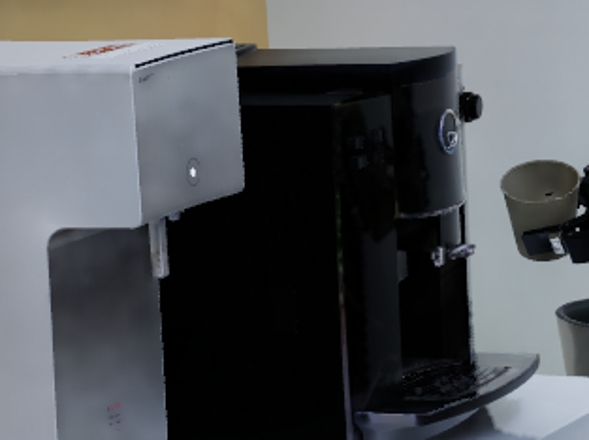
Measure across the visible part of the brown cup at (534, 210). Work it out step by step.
True size ≈ 6.0 cm
Edge pixels: (508, 210), (577, 210)
Size in pixels = 577 - 508 = 69 px
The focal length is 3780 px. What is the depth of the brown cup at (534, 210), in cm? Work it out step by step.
Distance from the camera = focal length * true size / size in pixels = 3780 * 6.0 / 69 = 328.7 cm
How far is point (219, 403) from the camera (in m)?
3.359
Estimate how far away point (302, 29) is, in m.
4.166
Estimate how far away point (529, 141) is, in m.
4.085
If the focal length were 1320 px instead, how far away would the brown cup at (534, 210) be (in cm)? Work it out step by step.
Distance from the camera = focal length * true size / size in pixels = 1320 * 6.0 / 69 = 114.8 cm
